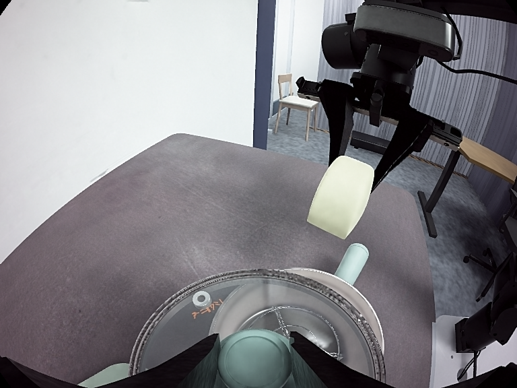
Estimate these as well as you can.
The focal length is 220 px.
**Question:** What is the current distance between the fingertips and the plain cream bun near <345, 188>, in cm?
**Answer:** 11.2

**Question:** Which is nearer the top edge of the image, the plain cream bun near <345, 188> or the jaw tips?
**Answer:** the plain cream bun near <345, 188>

